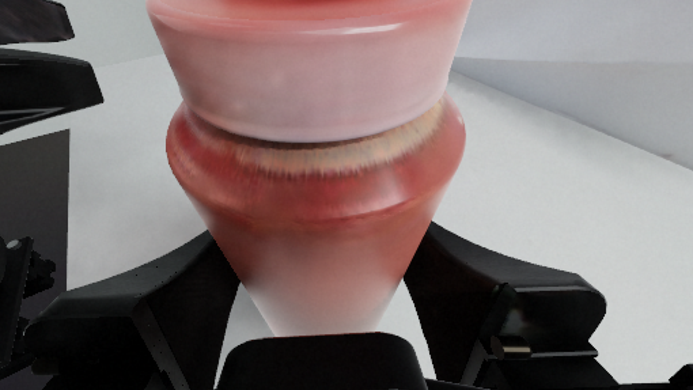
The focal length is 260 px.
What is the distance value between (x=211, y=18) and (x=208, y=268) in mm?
71

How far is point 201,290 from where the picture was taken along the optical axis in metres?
0.071

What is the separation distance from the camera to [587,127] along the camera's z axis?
1.458 ft

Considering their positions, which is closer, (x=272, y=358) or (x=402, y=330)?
(x=272, y=358)

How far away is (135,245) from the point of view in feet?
0.811

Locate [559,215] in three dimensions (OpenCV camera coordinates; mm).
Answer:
(235, 25, 314)

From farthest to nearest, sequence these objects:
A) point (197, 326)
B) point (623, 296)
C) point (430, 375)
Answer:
point (623, 296)
point (430, 375)
point (197, 326)

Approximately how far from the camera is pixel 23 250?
0.208 meters

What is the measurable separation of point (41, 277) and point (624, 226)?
603mm

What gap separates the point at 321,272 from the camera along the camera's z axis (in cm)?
5.2

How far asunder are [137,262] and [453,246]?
0.958 ft

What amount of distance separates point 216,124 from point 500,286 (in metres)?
0.063

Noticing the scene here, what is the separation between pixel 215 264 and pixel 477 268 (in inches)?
3.09

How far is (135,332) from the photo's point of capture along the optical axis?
4.6 cm

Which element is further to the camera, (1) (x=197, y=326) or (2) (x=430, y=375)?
(2) (x=430, y=375)

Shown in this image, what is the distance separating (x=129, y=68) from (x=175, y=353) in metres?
0.728

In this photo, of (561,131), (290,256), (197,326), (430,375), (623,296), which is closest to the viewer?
(290,256)

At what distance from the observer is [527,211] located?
31.5 centimetres

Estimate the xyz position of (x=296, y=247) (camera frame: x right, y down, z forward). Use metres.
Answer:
(-0.009, 0.010, 0.045)

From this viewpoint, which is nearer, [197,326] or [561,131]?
[197,326]

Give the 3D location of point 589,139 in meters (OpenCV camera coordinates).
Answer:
(0.354, -0.080, 0.421)

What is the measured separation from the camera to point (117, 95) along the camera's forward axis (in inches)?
17.82

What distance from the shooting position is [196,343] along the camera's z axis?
2.63 inches
